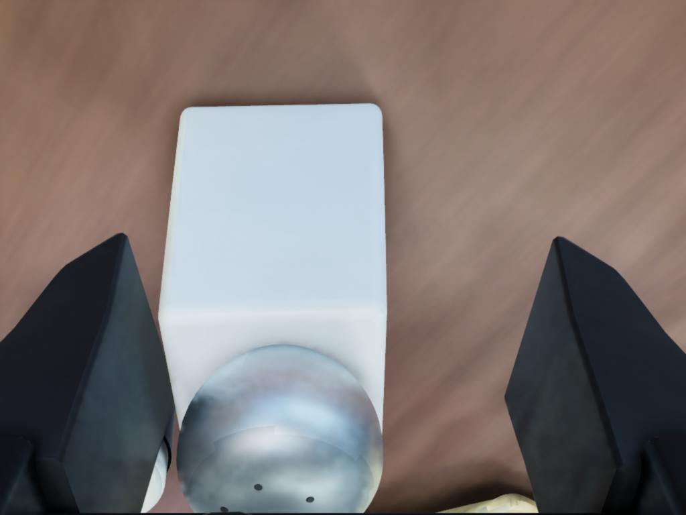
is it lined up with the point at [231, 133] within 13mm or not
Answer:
no
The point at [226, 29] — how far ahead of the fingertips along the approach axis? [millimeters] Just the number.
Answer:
45
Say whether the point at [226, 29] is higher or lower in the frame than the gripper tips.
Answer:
higher
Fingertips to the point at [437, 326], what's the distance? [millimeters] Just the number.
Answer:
66
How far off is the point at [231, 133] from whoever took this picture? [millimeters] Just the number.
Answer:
126
